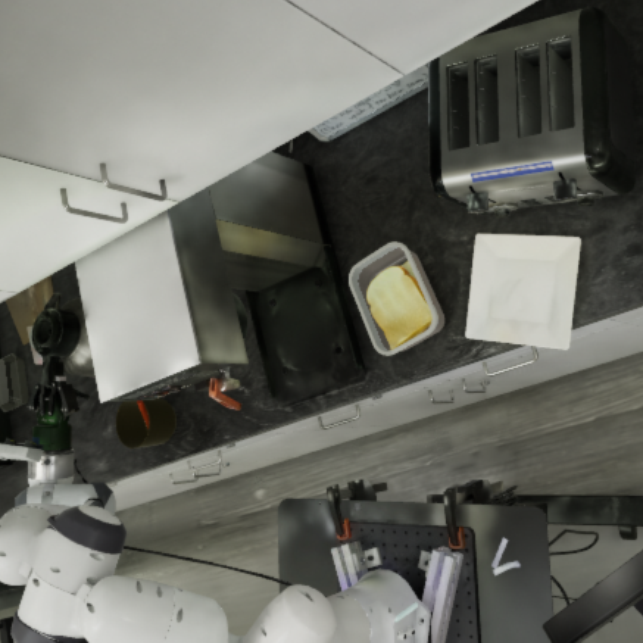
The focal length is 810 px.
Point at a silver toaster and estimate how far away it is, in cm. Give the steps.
Pixel: (553, 131)
Edge pixels: (428, 127), (632, 100)
Apparent size = √((632 - 428)² + (127 - 100)²) = 206 px
Real size ≈ 31.0 cm
Depth = focal length × real size / apparent size = 810 × 31.0 / 206 = 121.9 cm
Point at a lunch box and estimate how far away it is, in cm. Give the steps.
Pixel: (359, 284)
Edge pixels: (373, 252), (415, 343)
Apparent size = √((415 - 373)² + (343 - 252)²) = 100 px
Real size ≈ 18.6 cm
Depth = focal length × real size / apparent size = 810 × 18.6 / 100 = 150.7 cm
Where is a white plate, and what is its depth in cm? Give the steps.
Pixel: (512, 281)
Edge pixels: (516, 344), (528, 235)
Apparent size = √((528 - 516)² + (344 - 235)²) = 110 px
Real size ≈ 18.1 cm
Depth = focal length × real size / apparent size = 810 × 18.1 / 110 = 133.3 cm
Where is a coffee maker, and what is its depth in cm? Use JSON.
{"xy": [278, 224], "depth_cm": 145.4}
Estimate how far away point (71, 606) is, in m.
1.136
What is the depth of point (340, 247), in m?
1.583
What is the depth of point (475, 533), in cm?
149.9
